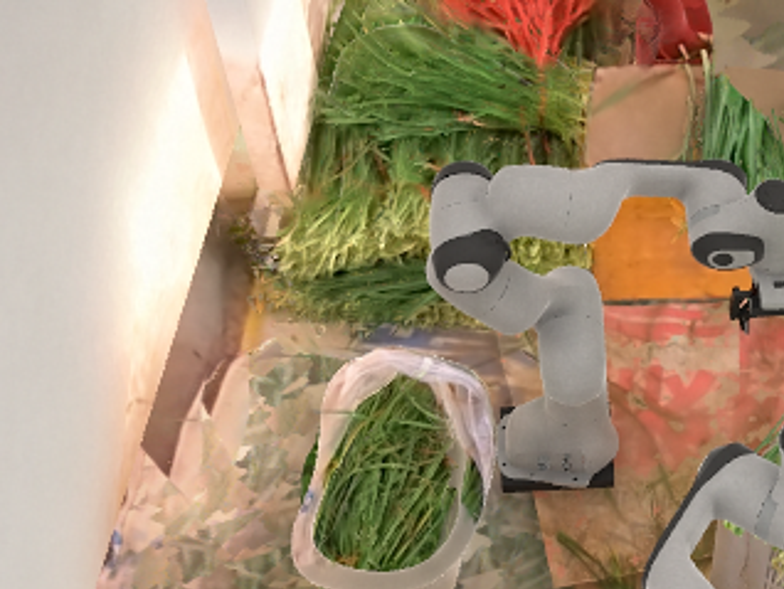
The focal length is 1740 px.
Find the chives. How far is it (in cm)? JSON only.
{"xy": [740, 146], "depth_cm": 308.6}
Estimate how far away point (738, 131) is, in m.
3.104
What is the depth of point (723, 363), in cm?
325.8
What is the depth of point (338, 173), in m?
3.320
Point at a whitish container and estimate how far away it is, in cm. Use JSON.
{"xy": [378, 378], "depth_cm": 284.7}
